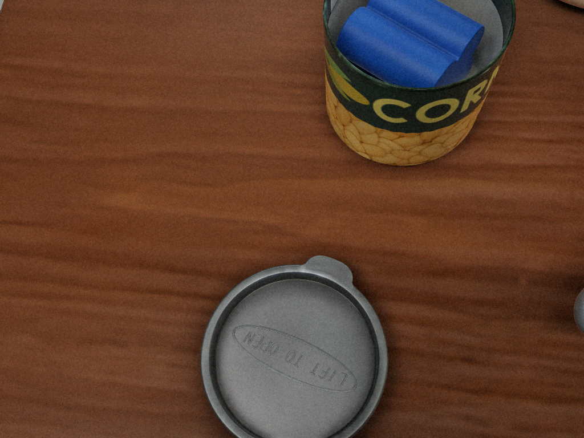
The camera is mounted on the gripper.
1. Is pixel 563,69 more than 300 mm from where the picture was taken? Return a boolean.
false
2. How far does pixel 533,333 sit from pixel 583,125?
approximately 89 mm
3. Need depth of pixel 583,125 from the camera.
approximately 235 mm
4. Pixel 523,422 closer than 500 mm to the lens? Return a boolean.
true
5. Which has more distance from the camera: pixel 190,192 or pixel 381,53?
pixel 190,192
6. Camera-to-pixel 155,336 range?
approximately 217 mm
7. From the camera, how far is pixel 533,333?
approximately 207 mm
